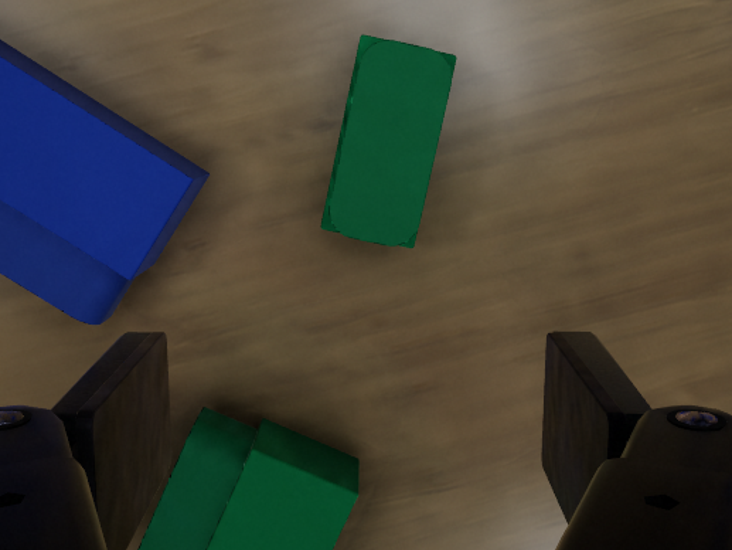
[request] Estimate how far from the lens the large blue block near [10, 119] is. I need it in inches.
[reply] 10.4 inches
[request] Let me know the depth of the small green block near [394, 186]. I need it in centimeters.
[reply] 26.0 centimeters
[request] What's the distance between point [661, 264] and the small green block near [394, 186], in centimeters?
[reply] 10.8 centimeters
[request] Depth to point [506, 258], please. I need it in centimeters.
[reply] 30.4 centimeters
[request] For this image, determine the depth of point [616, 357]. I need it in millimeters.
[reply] 311 millimeters
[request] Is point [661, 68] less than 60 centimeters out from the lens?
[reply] yes
